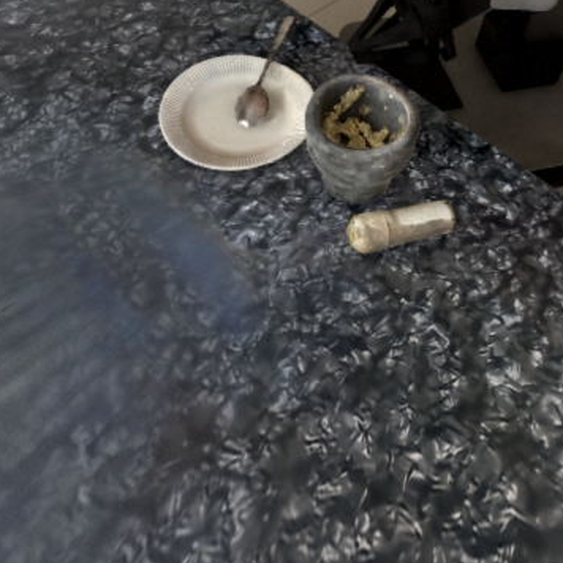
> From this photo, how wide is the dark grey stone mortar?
About 9.9 centimeters.
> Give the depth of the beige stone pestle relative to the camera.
About 42.9 centimeters.
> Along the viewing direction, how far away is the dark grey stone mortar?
About 45.1 centimeters.
